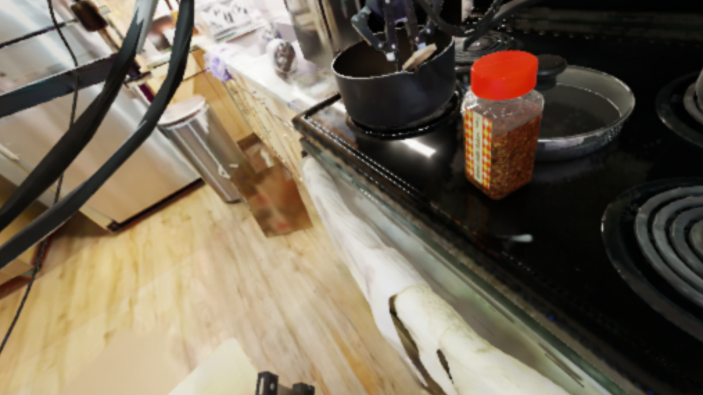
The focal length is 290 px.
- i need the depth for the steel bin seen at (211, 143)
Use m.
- Roughly 1.70 meters from the viewpoint.
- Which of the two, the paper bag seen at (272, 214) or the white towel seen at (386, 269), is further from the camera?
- The paper bag lies farther out.
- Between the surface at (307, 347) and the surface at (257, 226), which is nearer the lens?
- The surface at (307, 347) is closest.
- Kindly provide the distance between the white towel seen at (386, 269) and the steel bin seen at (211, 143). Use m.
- I'd say 1.63 meters.
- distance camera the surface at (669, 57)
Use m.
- About 0.42 meters from the camera.
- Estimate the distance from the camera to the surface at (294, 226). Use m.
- About 1.64 meters from the camera.
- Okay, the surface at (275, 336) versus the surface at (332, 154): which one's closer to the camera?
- The surface at (332, 154), I think.
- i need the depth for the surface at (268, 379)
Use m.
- Around 0.41 meters.
